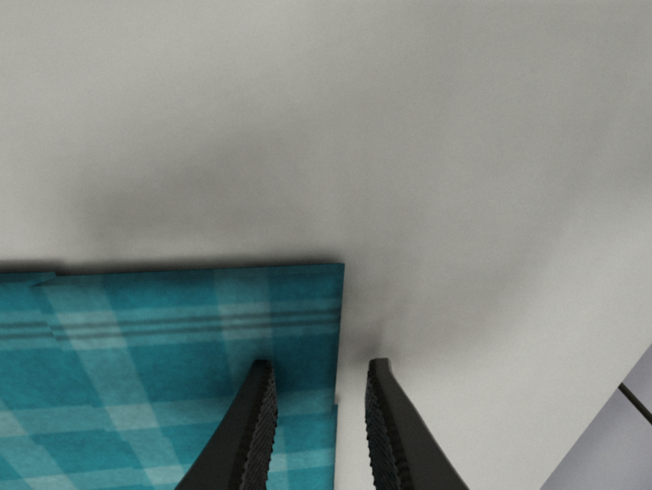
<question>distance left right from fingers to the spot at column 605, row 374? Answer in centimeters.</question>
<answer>It comes to 11.5 centimetres to the right.</answer>
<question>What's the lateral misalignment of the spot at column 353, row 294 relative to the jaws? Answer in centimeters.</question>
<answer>For the spot at column 353, row 294: 1.0 centimetres to the right.</answer>
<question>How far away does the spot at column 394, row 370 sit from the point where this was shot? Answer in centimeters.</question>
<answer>It's 12.5 centimetres away.</answer>
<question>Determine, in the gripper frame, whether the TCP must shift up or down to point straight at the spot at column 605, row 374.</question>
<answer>In the gripper's own frame, the vertical direction toward the spot at column 605, row 374 is down.</answer>
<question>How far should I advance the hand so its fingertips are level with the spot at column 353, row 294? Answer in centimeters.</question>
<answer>About 0.7 centimetres.</answer>
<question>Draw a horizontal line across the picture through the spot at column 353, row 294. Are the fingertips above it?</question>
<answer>No.</answer>
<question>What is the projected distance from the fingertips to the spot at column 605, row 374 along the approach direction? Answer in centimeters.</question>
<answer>About 2.0 centimetres.</answer>
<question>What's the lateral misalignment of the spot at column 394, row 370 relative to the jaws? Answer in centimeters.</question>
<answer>2.6 centimetres to the right.</answer>
